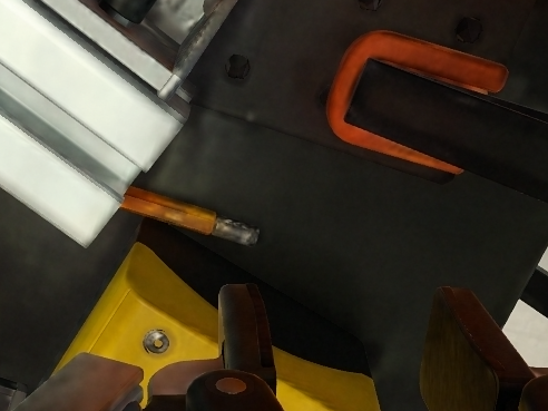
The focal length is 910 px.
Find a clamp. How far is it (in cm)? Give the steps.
Pixel: (436, 81)
Endpoints: (447, 171), (482, 57)
Size in the image = sqrt((482 - 447)**2 + (171 - 57)**2) = 119 px
True size ~ 2.8 cm
Depth = focal length * true size / size in the image = 910 * 2.8 / 119 = 21.4 cm
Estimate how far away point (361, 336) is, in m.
0.274
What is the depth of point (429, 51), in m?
0.217
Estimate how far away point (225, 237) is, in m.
0.259
